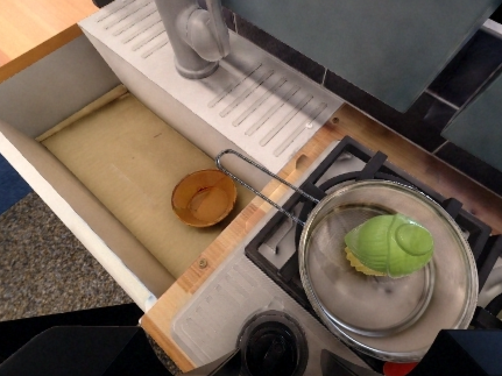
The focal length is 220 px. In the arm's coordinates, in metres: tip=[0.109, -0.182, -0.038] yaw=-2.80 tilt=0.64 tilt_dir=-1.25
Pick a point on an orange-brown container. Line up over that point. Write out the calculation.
Orange-brown container: at (195, 193)
Spot straight below the gripper: (280, 350)
Gap right in the picture ≈ -0.111 m
Gap up in the picture ≈ 0.157 m
Picture right, in the arm's axes = (cos(yaw), sin(yaw)) = (cos(-2.80), sin(-2.80)) = (-0.942, -0.335)
Picture up, in the arm's axes = (-sin(yaw), cos(yaw)) = (0.335, -0.942)
Move = gap right × picture right + gap up × picture up = -0.111 × (-0.942, -0.335) + 0.157 × (0.335, -0.942) = (0.157, -0.111) m
New position = tip + move = (0.109, -0.182) + (0.157, -0.111) = (0.266, -0.293) m
Distance to move = √(0.157² + (-0.111)²) = 0.192 m
Already lined up (within 0.02 m)? 0.192 ≥ 0.02, so no
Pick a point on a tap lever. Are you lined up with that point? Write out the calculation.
Tap lever: at (214, 44)
Spot straight below the gripper: (280, 350)
Gap right in the picture ≈ -0.058 m
Gap up in the picture ≈ 0.243 m
Picture right, in the arm's axes = (cos(yaw), sin(yaw)) = (cos(-2.80), sin(-2.80)) = (-0.942, -0.335)
Picture up, in the arm's axes = (-sin(yaw), cos(yaw)) = (0.335, -0.942)
Move = gap right × picture right + gap up × picture up = -0.058 × (-0.942, -0.335) + 0.243 × (0.335, -0.942) = (0.136, -0.209) m
New position = tip + move = (0.109, -0.182) + (0.136, -0.209) = (0.245, -0.391) m
Distance to move = √(0.136² + (-0.209)²) = 0.249 m
Lined up (within 0.02 m)? 0.249 ≥ 0.02, so no
